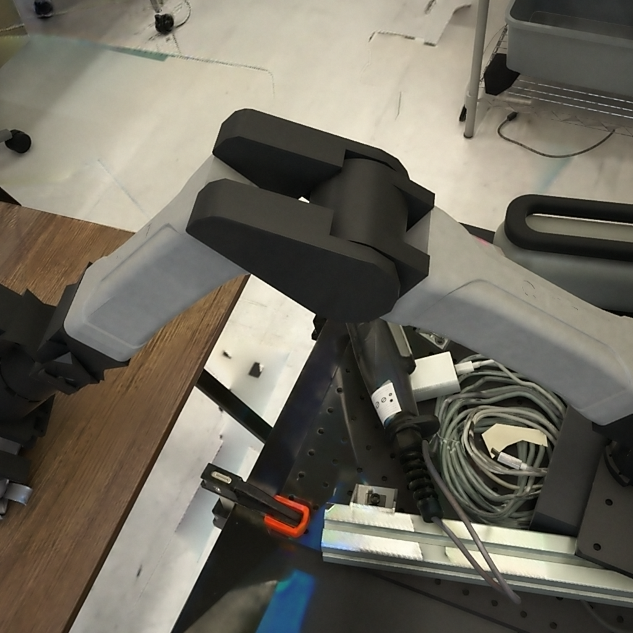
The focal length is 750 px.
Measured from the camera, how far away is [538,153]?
6.522 feet

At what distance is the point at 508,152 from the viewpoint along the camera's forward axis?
200.5 cm

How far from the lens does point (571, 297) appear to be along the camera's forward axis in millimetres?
498

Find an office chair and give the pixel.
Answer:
(18, 146)

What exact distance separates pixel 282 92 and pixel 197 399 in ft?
3.433

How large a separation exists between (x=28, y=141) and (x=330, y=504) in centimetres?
182.3

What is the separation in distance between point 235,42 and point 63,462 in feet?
6.293

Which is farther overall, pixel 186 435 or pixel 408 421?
pixel 186 435

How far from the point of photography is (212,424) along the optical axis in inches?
62.46

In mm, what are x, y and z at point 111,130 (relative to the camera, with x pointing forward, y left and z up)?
(2183, 595, 541)

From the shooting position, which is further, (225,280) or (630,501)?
(630,501)

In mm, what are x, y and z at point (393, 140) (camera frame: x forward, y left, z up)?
(2066, -212, 483)

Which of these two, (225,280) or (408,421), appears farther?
(408,421)

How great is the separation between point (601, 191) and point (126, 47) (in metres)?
1.532

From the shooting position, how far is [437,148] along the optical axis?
2.035 meters

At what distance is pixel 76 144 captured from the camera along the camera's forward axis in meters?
2.157

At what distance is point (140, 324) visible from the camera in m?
0.529

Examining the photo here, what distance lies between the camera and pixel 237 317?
174.8cm
